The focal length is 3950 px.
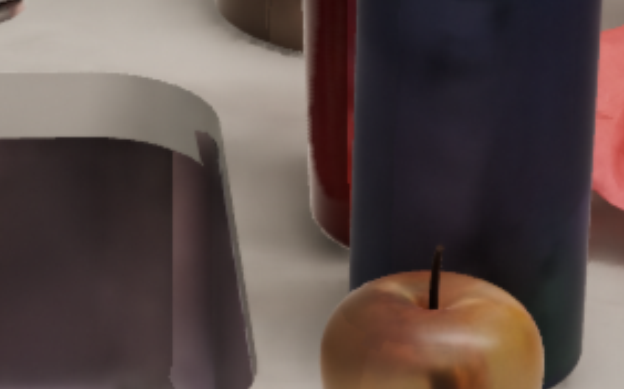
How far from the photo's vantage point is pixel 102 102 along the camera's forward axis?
1417mm

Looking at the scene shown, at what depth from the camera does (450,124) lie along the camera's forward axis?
45.37 inches

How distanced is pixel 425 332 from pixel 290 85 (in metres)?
0.30

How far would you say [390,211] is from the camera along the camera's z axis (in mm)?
1174

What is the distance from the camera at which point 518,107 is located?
3.775 ft

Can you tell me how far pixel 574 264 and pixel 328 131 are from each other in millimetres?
117

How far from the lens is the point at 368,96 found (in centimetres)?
116.9

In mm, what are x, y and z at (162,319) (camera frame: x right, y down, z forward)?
(-55, 46, 1454)

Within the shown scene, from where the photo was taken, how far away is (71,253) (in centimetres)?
144.9

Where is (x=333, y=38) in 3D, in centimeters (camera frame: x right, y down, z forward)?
(0.7, -4.9, 125.3)

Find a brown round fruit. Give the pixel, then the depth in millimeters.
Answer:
(432, 343), 1116 millimeters

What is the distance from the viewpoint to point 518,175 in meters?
1.16

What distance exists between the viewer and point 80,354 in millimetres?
1468
